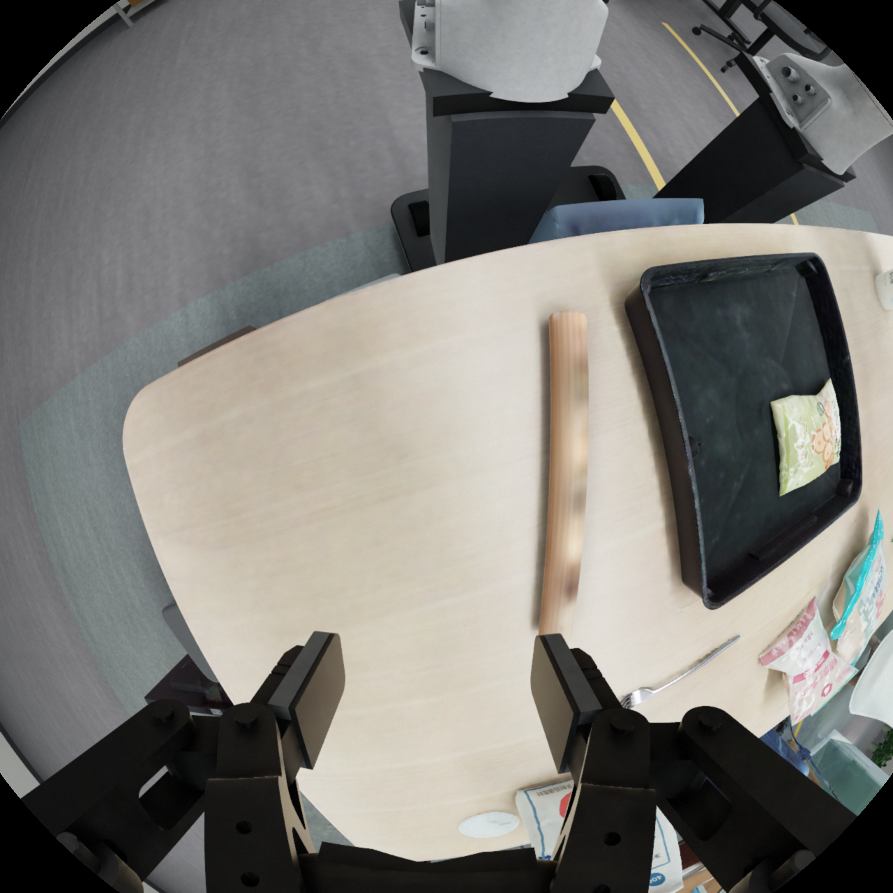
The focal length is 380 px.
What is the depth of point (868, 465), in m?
0.28
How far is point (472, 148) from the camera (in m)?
0.29
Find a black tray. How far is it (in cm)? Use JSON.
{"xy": [729, 341], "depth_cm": 26.2}
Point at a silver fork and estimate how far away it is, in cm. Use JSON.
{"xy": [643, 697], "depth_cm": 28.8}
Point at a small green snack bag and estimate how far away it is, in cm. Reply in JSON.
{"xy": [801, 420], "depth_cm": 24.7}
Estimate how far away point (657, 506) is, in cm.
27.5
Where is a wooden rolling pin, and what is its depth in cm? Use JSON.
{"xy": [566, 503], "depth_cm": 24.5}
